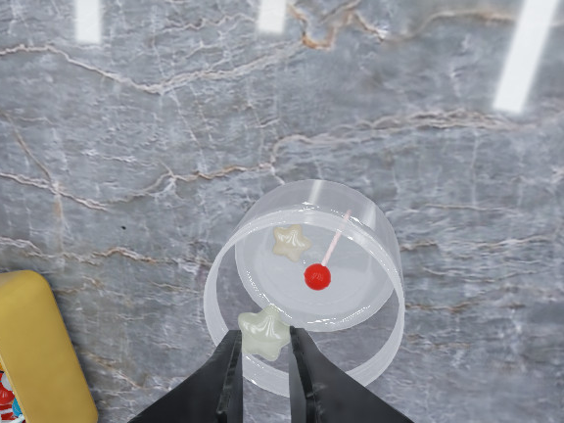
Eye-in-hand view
**Question:** Work out how far the jelly star at column 259, row 331 is from the camera's viewpoint. Give it in mm.
**Answer:** 161 millimetres

**Question:** what depth is the surface at column 323, row 380 at
Give it in mm.
**Answer:** 126 millimetres

**Question:** Please report the distance between the lens and the lollipop at column 313, row 275. Give it in mm.
**Answer:** 237 millimetres

**Question:** Q: distance between the jelly star at column 259, row 331 and the lollipop at column 313, row 275? Give it in mm.
**Answer:** 80 millimetres

**Question:** How far does the camera sit from the surface at column 94, row 37? Give it in mm.
**Answer:** 235 millimetres

**Question:** Which is closer to where the photo was taken from, the surface at column 84, row 331 or the surface at column 127, row 140?
**Answer:** the surface at column 127, row 140

**Question:** The surface at column 119, row 254 is how far from the camera? Give it in mm.
**Answer:** 272 millimetres

**Question:** Estimate the camera's range to the surface at column 135, row 342. Give it in mm.
**Answer:** 290 millimetres

